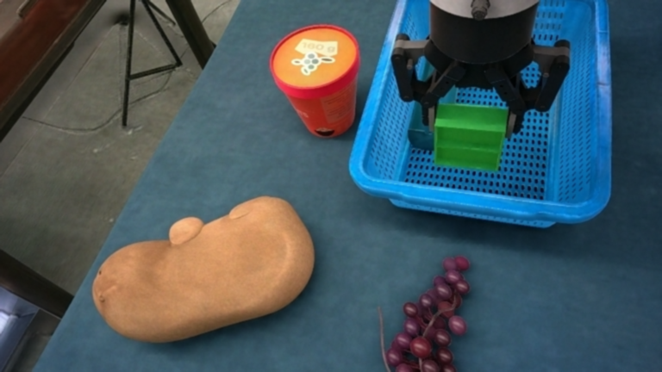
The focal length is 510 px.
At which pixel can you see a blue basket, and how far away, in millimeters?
(593, 49), 609 millimeters

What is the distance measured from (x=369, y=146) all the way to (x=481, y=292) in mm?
207

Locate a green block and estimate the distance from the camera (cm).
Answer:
(469, 149), 48.5 cm

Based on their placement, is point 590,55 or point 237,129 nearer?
point 590,55

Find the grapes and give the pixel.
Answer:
(442, 299)

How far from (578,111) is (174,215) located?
0.53 metres

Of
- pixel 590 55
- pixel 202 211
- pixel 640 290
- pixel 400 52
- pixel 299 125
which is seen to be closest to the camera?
pixel 400 52

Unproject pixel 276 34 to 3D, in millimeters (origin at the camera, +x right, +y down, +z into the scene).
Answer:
(-93, -258, 873)

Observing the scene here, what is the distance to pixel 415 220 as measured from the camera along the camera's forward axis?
0.64m

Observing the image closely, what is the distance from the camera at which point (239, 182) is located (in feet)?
2.35

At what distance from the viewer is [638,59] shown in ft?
2.34

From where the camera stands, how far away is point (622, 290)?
0.55 m

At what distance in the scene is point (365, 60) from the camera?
2.636 ft

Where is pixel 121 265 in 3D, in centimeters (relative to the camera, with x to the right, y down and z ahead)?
(-22.3, 8.5, 54.4)

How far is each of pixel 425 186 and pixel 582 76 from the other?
0.26 meters

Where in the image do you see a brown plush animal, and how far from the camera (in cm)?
[259,244], 56.4 cm

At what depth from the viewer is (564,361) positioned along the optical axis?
52.2 centimetres

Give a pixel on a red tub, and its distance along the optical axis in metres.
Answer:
[324, 111], 0.667 metres

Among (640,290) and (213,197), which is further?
(213,197)

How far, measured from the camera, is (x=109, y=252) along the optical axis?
0.69 meters

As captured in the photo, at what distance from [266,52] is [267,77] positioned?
0.200ft

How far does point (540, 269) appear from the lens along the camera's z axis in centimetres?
57.7
